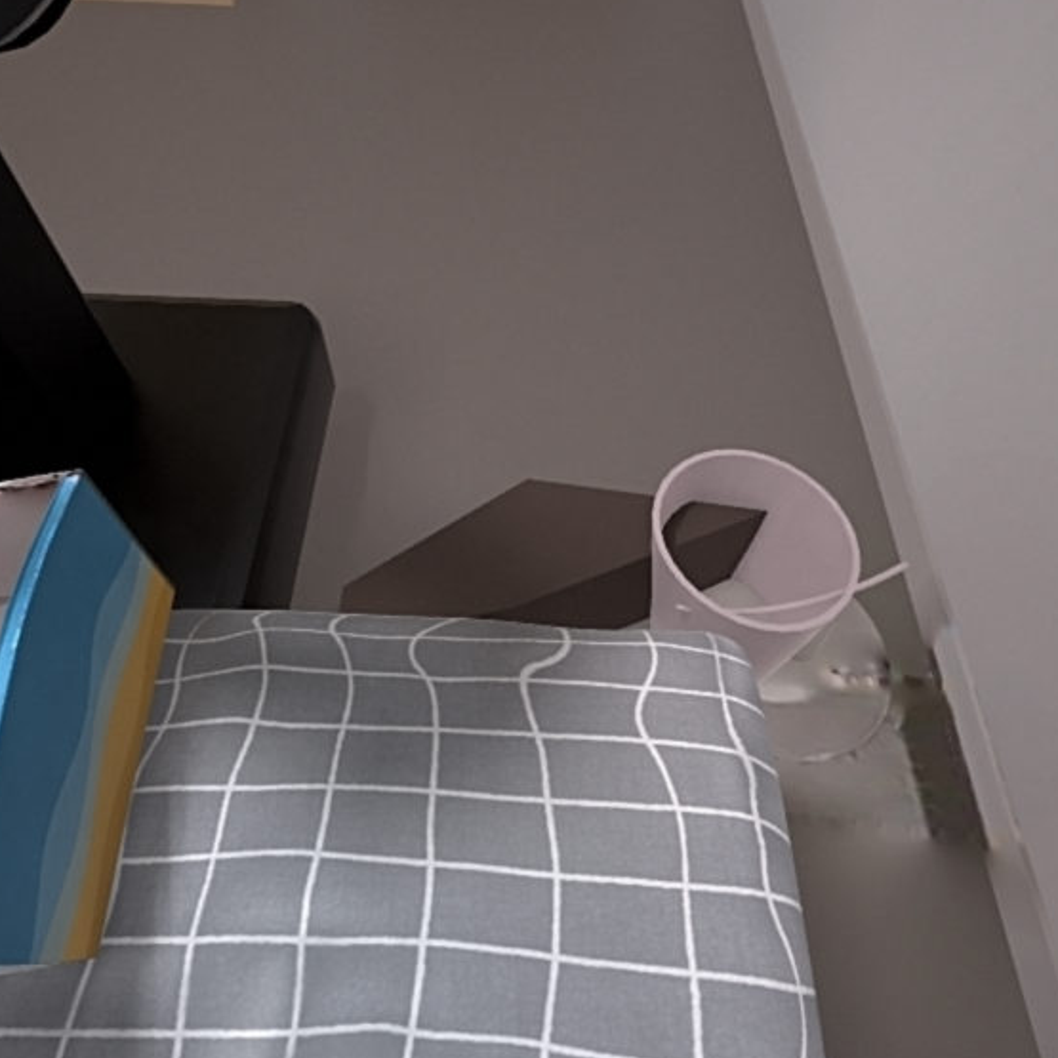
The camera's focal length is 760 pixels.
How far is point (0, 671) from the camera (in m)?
0.327
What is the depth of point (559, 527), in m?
0.962
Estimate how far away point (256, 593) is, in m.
0.867
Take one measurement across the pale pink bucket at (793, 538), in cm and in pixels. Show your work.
Real span ≈ 23.4 cm
Edges: (659, 489), (817, 630)
Apparent span = √((817 - 659)² + (630 - 489)²) = 212 px
